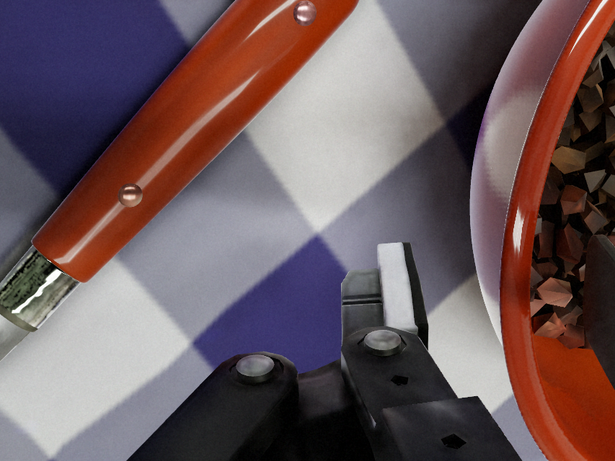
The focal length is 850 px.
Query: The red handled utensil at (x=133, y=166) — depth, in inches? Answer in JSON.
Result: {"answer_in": 7}
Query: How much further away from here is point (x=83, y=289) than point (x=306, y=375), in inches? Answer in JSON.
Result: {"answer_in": 2}
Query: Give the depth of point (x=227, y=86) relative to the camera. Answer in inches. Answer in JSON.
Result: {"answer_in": 7}
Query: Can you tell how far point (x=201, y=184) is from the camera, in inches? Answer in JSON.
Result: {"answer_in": 7}
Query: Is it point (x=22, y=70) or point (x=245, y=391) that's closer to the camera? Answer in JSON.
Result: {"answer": "point (x=245, y=391)"}
